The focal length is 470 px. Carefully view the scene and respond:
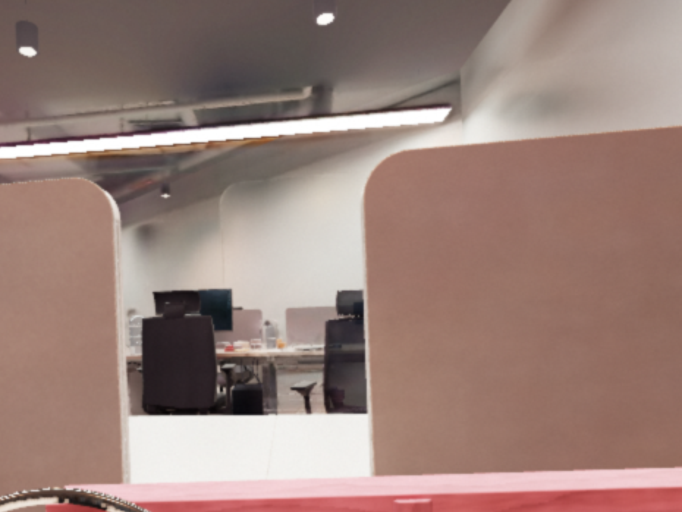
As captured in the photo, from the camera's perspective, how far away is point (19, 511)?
0.302 meters

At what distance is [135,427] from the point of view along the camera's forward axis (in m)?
0.858

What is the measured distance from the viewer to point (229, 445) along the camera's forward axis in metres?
0.750

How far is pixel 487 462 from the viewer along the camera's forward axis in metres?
0.357

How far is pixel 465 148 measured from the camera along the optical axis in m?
0.388

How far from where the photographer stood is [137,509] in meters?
0.051

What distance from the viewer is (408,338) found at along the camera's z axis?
0.363 m

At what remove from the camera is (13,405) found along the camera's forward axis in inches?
12.38

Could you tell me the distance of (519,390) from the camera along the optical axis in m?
0.367

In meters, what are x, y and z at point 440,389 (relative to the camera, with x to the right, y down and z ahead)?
(0.063, 0.104, 0.360)
